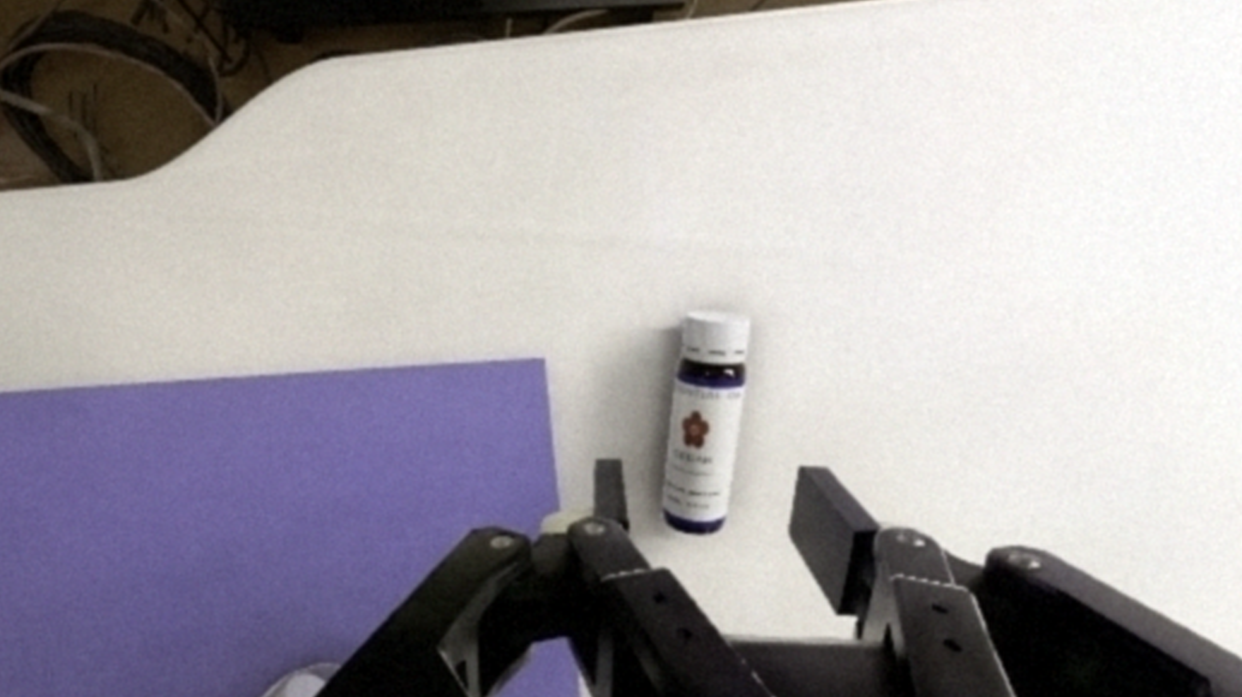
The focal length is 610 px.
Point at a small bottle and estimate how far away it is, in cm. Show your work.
Pixel: (702, 472)
Endpoints: (691, 533), (712, 363)
Size in pixels = sqrt((712 - 691)^2 + (533 - 363)^2) = 171 px
Actual size: about 6.3 cm
Depth = focal length * actual size / size in pixels = 610 * 6.3 / 171 = 22.5 cm
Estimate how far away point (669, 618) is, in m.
0.091
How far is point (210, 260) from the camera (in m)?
0.223
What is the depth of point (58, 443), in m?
0.251
